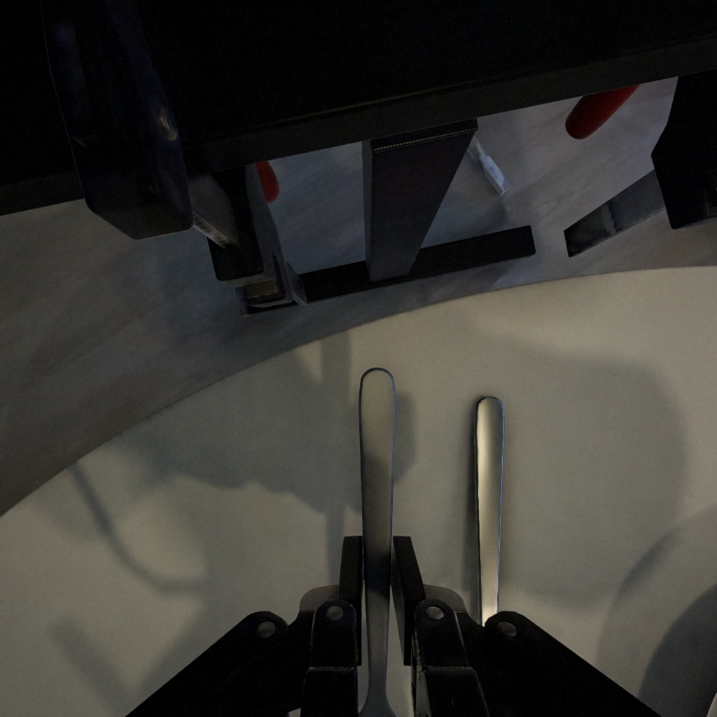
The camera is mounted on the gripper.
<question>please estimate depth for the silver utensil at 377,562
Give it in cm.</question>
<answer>approximately 15.1 cm</answer>
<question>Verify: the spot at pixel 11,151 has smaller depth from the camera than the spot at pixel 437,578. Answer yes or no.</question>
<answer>yes</answer>
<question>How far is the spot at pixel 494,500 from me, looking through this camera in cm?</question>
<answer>approximately 18.8 cm</answer>
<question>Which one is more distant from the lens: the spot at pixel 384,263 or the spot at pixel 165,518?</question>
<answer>the spot at pixel 384,263</answer>
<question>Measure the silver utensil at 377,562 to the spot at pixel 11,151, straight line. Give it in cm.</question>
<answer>approximately 17.1 cm</answer>
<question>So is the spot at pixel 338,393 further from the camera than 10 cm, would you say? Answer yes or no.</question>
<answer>yes</answer>
